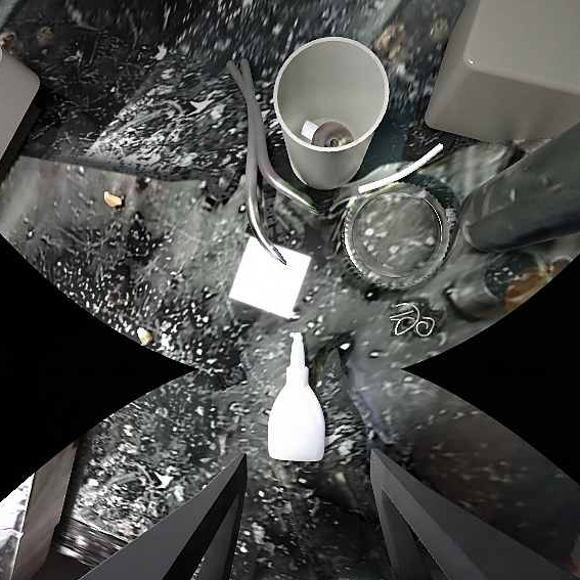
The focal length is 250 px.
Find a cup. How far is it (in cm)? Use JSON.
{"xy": [347, 64], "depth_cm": 14.1}
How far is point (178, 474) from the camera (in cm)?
19.3
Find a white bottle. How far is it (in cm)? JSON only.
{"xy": [304, 443], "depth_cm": 17.0}
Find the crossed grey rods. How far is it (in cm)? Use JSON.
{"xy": [256, 141], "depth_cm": 18.0}
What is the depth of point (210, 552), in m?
0.08
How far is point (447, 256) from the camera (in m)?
0.18
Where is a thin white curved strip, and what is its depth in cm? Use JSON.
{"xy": [409, 169], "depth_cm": 17.2}
